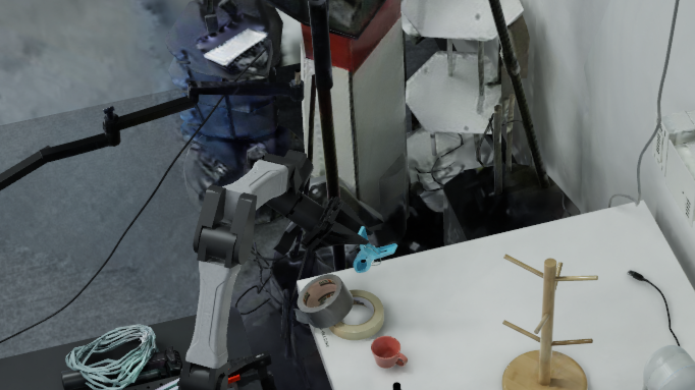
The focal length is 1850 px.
* **point (342, 31) distance to camera:** 408 centimetres
* **camera-to-point (402, 360) distance:** 363 centimetres
* **the grey duct tape roll at (321, 289) depth (from camera):** 372 centimetres
* **distant one of point (676, 364), the beige masking tape roll at (344, 333):** the beige masking tape roll at (344, 333)
* **distance point (678, 265) to the wooden stand at (527, 385):** 46 centimetres
* **point (678, 265) observed depth:** 378 centimetres
* **camera-to-wooden stand at (527, 385) distance:** 355 centimetres
